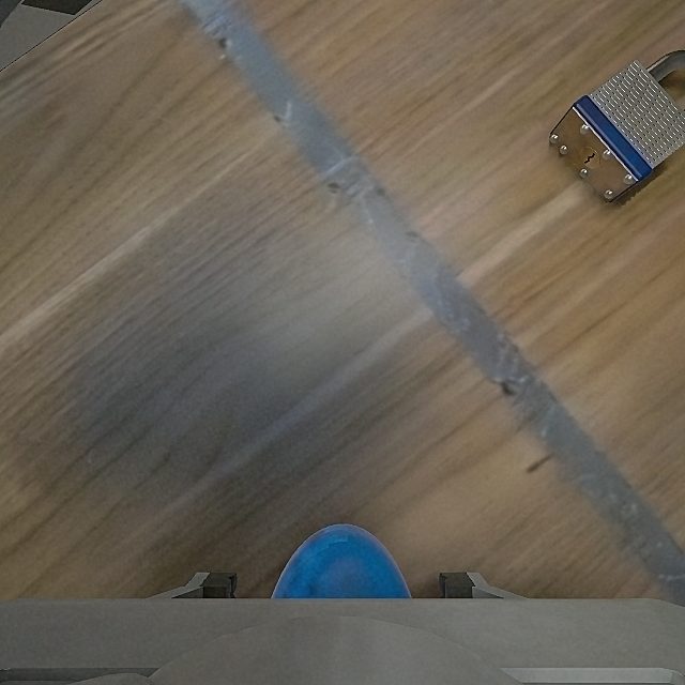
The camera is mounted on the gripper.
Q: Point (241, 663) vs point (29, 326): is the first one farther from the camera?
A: No.
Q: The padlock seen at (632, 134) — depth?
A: 206 millimeters, roughly.
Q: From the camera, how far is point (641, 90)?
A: Depth: 208 millimeters.
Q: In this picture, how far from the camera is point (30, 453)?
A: I'd estimate 214 millimeters.
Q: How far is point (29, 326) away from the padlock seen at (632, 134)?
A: Estimated: 276 millimeters.
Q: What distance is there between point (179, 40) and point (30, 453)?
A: ~205 millimeters
